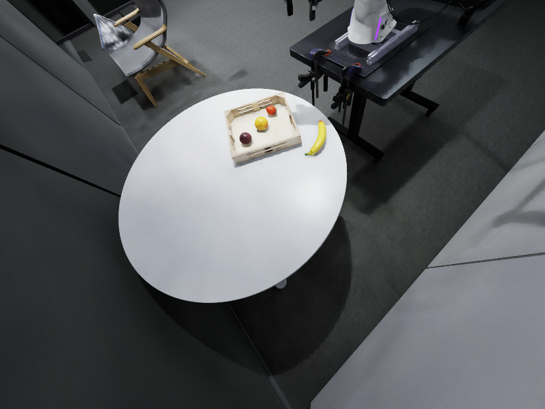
Hey, which is nearer the camera, pixel <445, 298> or pixel <139, 396>?
=> Pixel <139, 396> is closer.
Is it the case that pixel <219, 388> lies farther from the camera than pixel <7, 211>? Write 1 for yes and 0 for no.
=> 1
Looking at this photo, would you say the wooden tray near <285, 130> is nearer to the camera than pixel <245, 91>? Write 1 for yes and 0 for no.
=> 1
Which of the two, pixel <325, 177> or pixel <368, 105>, is further from the camera?
=> Pixel <368, 105> lies farther out.
How far do you reckon pixel <219, 388> is from the wooden tray near <285, 130>?
=> Just about 1.096 m.
Distance, pixel <7, 211> to pixel <368, 105>?
=> 2.189 m
how far is pixel <325, 177> from pixel <445, 298> in real life
=> They're about 0.687 m apart.
